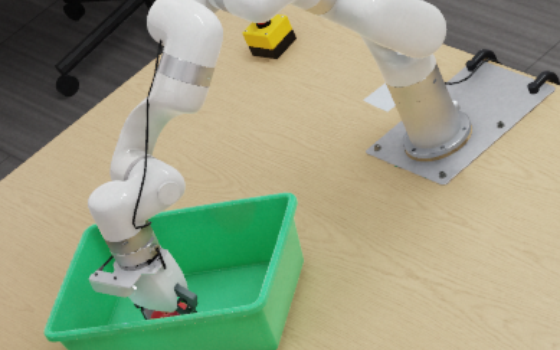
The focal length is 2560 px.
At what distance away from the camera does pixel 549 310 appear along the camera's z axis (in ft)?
13.37

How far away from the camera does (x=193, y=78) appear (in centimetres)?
414.7

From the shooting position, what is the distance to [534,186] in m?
4.34

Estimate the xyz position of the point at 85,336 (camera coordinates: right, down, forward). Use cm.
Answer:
(-32.3, 26.8, 427.1)

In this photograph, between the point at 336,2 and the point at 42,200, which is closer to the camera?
the point at 336,2

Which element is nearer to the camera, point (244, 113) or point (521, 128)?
point (521, 128)

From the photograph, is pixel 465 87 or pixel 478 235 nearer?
pixel 478 235

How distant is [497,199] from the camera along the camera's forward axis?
4.35 m

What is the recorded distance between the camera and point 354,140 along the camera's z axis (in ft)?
15.24

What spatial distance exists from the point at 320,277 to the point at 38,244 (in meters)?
0.65

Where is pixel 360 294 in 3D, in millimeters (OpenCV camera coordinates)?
(135, 200, 4286)

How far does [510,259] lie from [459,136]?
36.0cm

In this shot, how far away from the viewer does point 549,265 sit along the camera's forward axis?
4.16 meters

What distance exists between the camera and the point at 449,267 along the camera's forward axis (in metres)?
4.26

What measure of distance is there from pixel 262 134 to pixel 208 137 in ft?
0.39

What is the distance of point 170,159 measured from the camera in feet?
15.81

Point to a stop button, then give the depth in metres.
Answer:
(256, 35), 4.940 metres

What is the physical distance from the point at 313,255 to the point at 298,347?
236mm
